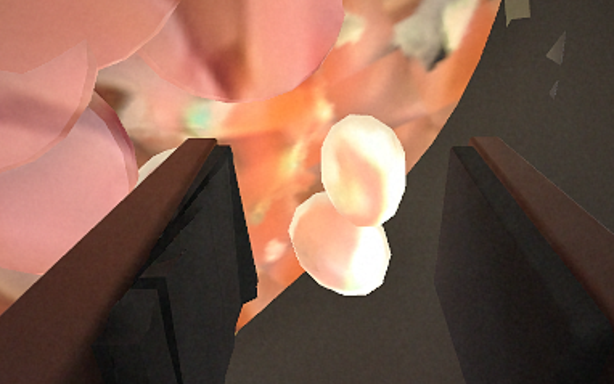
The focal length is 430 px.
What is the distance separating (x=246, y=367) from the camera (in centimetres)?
13.4

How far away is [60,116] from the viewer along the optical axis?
7.0cm

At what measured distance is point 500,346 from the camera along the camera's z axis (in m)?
0.04

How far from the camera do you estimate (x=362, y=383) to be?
116mm

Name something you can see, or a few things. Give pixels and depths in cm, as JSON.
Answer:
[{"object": "small egg", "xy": [352, 147], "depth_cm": 9.1}]

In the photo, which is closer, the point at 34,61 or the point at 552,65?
the point at 34,61

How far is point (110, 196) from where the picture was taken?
3.36 inches

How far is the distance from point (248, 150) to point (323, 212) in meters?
0.02

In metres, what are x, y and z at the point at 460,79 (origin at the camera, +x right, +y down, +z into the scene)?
(0.033, -0.024, 0.089)

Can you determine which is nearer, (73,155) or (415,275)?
(73,155)

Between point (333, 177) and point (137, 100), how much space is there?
42 mm

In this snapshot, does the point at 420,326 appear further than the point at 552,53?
Yes

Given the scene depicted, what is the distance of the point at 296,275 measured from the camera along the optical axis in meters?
0.12

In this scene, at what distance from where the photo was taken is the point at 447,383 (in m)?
0.10

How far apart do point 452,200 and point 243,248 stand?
32 mm

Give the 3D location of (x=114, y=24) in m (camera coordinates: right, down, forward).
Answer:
(-0.028, -0.024, 0.064)

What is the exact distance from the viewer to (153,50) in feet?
0.23

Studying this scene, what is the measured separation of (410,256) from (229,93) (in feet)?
0.25
